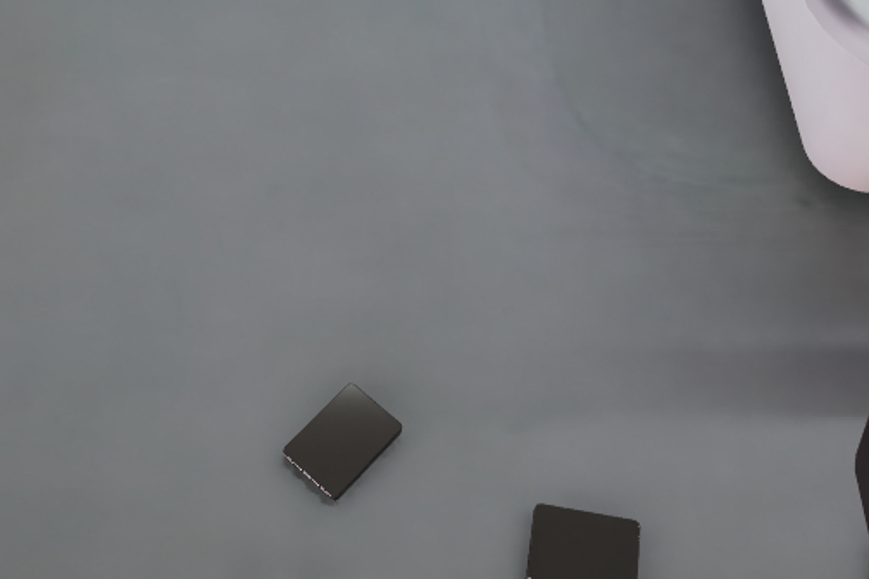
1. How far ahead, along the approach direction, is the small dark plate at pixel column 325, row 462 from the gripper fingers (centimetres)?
5.8 cm
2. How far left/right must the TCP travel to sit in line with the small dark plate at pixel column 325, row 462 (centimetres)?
1.1 cm left
